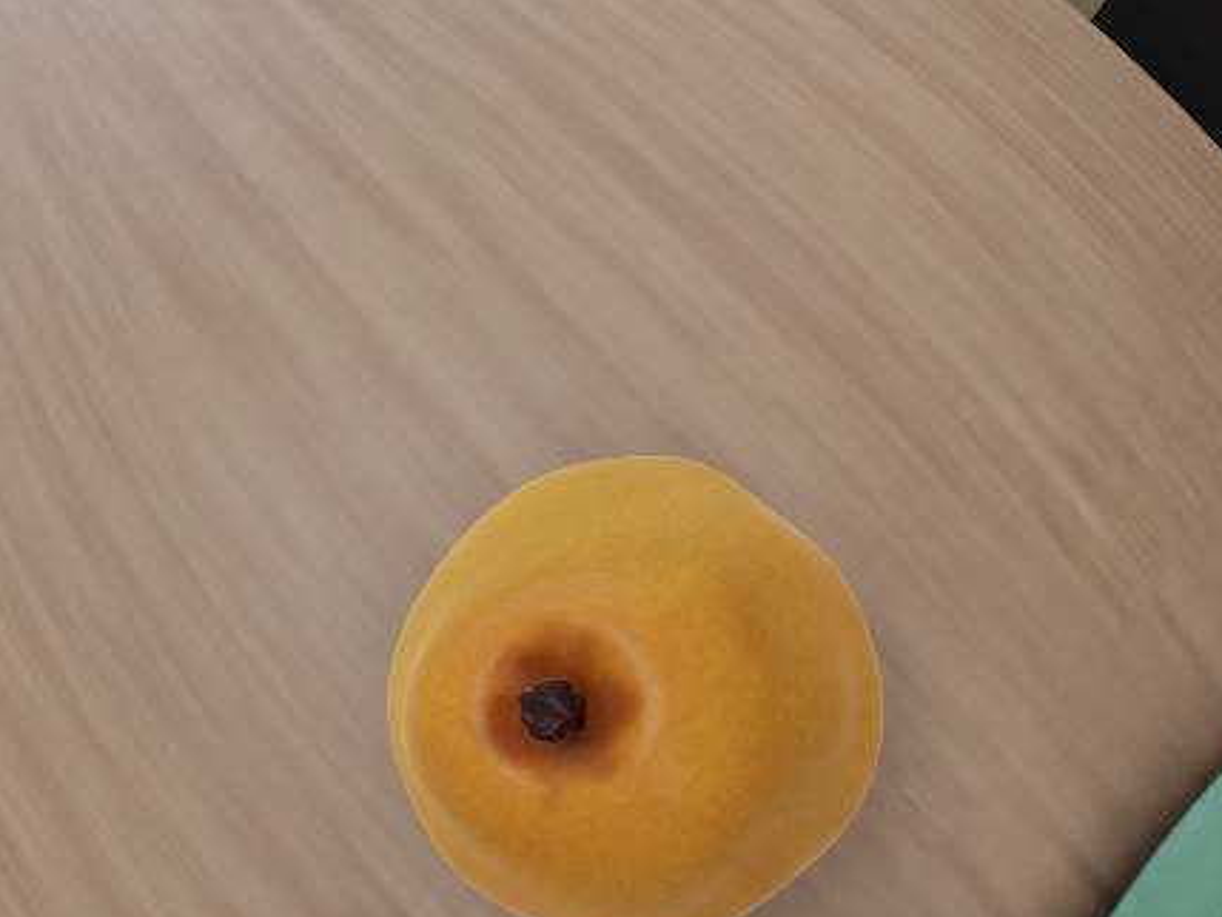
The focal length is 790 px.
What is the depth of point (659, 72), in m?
0.174
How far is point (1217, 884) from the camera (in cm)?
12.6
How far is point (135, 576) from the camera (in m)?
0.147
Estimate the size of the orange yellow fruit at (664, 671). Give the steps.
Actual size ~ 5.9 cm
Opposite edges: (460, 876), (803, 534)
Size in the image = sqrt((803 - 460)**2 + (876 - 534)**2) = 484 px
